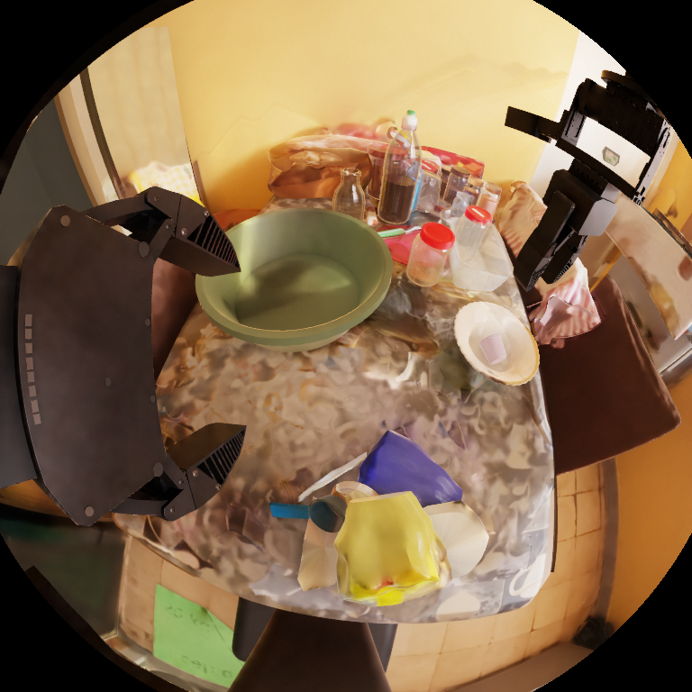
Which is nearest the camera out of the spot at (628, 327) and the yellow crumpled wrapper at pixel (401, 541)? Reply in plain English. Looks like the yellow crumpled wrapper at pixel (401, 541).
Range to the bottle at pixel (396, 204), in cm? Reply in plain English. Around 53.6 centimetres.
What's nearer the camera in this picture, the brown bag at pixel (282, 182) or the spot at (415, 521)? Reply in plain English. The spot at (415, 521) is closer.
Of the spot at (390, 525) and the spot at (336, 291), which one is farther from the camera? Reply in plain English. I'd go with the spot at (336, 291).
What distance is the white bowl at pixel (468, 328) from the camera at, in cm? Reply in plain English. That's 39.0 centimetres.
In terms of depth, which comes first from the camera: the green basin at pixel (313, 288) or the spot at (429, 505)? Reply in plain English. Closer: the spot at (429, 505)
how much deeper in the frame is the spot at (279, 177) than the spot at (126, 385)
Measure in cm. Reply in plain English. Approximately 54.7 centimetres.
